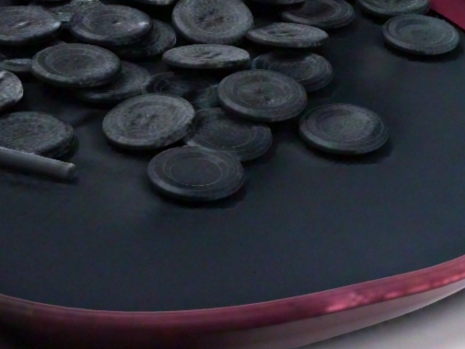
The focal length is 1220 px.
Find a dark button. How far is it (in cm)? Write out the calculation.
Position in the image: (206, 20)
Edges: (171, 15), (253, 21)
Apparent span = sqrt((253 - 171)**2 + (21 - 15)**2) = 82 px
Physical span ~ 2.5 cm
Distance from the camera = focal length * physical span / apparent span = 1220 * 2.5 / 82 = 37.2 cm
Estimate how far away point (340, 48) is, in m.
0.379
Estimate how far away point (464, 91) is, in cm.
36.3
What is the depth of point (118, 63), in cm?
34.3
